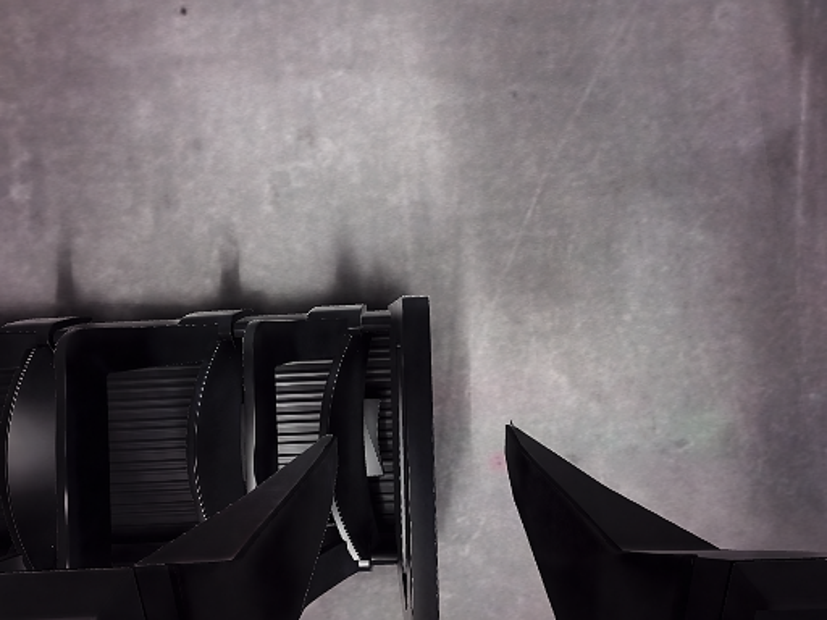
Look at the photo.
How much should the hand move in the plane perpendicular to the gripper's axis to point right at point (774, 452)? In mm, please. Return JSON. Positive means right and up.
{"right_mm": 173, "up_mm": -46}
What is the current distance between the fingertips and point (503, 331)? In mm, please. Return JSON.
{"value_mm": 91}
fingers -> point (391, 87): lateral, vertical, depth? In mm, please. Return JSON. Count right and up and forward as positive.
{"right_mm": -12, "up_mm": 126, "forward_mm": 116}
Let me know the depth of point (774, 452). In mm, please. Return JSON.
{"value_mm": 194}
